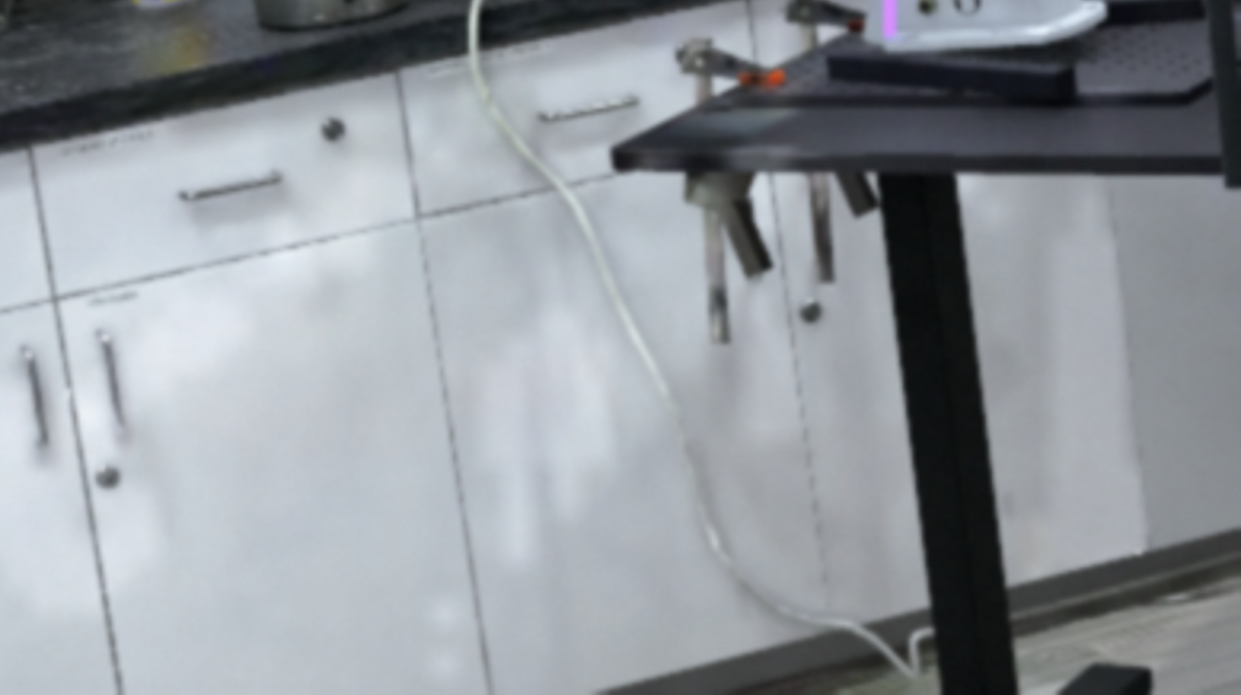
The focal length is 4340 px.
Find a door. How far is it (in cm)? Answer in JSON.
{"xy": [311, 416], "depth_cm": 448.6}
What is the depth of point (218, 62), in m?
4.388
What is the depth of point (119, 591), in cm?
444.6
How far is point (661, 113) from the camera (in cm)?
456.2
